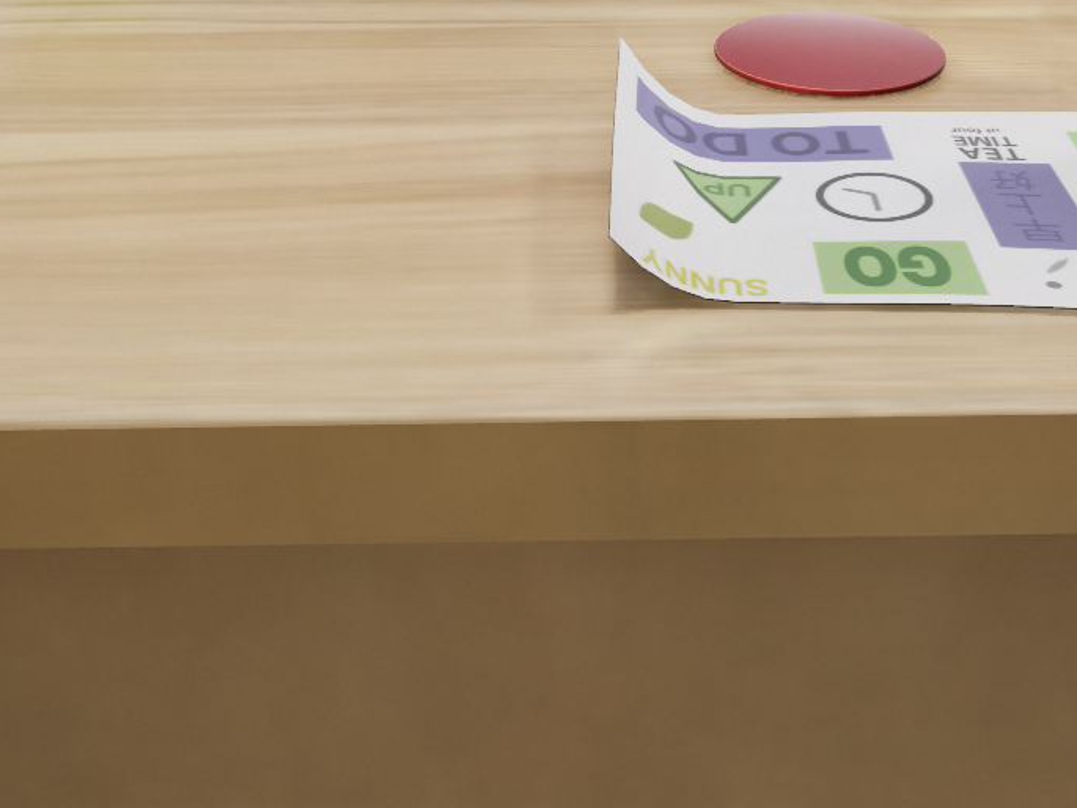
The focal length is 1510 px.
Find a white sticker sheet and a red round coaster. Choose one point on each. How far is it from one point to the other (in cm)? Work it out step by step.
White sticker sheet: pixel (1030, 246), depth: about 44.3 cm
Red round coaster: pixel (771, 62), depth: about 58.0 cm
Offset in the image plane: about 8.3 cm
Depth offset = 58.0 - 44.3 = 13.7 cm
Total distance = sqrt(offset in the image plane^2 + depth offset^2) = sqrt(8.3^2 + 13.7^2) = 16.0 cm
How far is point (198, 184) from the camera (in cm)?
50.0
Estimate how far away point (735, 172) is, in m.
0.49
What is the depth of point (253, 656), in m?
0.46
